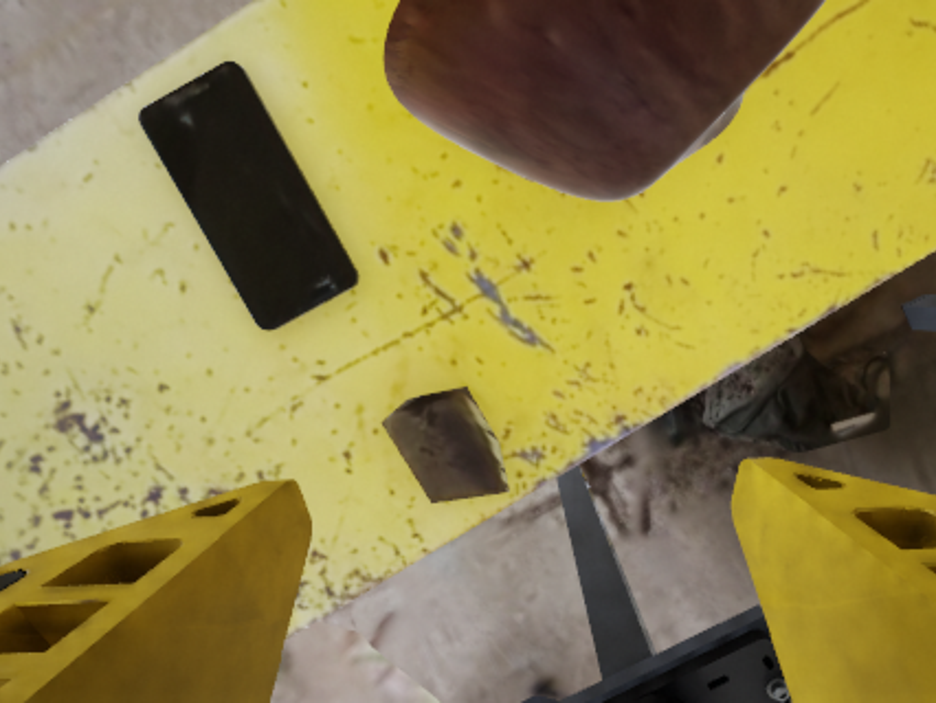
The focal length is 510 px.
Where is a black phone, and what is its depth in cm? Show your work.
Pixel: (205, 146)
Edges: (185, 83), (314, 309)
Size in pixels = √((314 - 185)² + (309 - 83)²) = 260 px
Physical size ≈ 15.1 cm
Depth = focal length × physical size / size in pixels = 510 × 15.1 / 260 = 29.6 cm
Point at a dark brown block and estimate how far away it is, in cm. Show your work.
Pixel: (453, 464)
Edges: (418, 395), (478, 496)
Size in pixels = √((478 - 418)² + (496 - 395)²) = 117 px
Physical size ≈ 7.2 cm
Depth = focal length × physical size / size in pixels = 510 × 7.2 / 117 = 31.4 cm
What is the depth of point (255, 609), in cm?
7.8
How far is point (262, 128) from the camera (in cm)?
30.6
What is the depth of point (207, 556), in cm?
6.7
